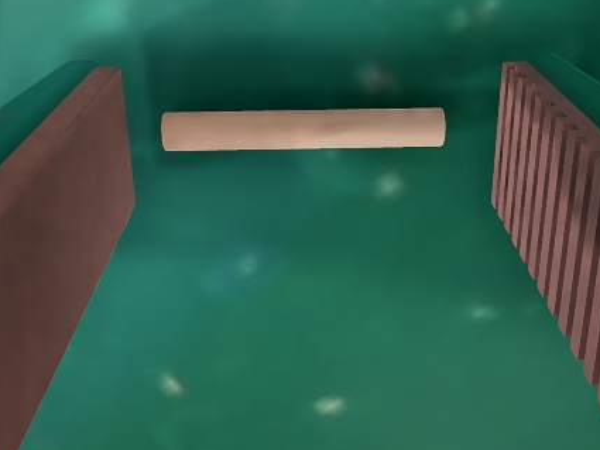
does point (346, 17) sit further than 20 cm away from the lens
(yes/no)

no

